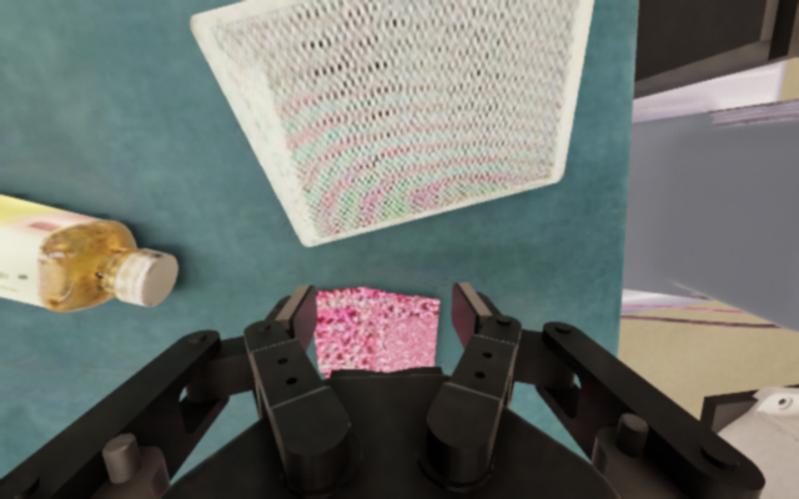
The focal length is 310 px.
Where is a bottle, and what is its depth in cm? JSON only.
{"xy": [35, 235], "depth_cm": 20.2}
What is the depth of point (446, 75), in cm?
17.3
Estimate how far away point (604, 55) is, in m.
0.244
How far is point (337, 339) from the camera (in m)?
0.293
